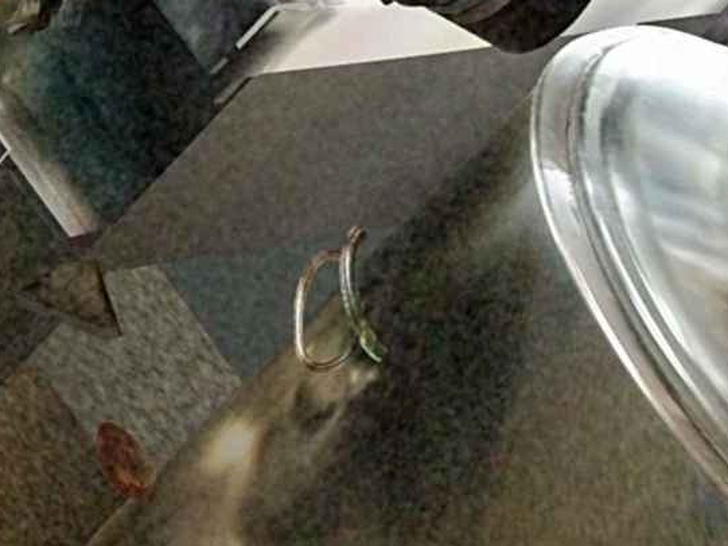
Prompt: What depth would a depth sensor at the camera report for the spot at <486, 373>?
Response: approximately 2.61 m

Prompt: What is the true 3D distance from the spot at <606, 397> to the spot at <551, 305>?
Response: approximately 0.07 m

Prompt: Estimate how far from the lens the spot at <693, 416> is.
Response: approximately 2.55 m

Prompt: Could you estimate how far the spot at <486, 249> is from the camera?
Response: approximately 2.65 m

Prompt: From the camera, how far is the spot at <503, 346>?
Response: approximately 2.61 m

Prompt: the depth at the spot at <606, 397>?
Response: approximately 2.55 m

Prompt: Estimate the distance between the camera and the spot at <333, 414>.
Response: approximately 2.71 m

Prompt: how far away is the spot at <551, 305> from the camera in this shot
Response: approximately 2.59 m

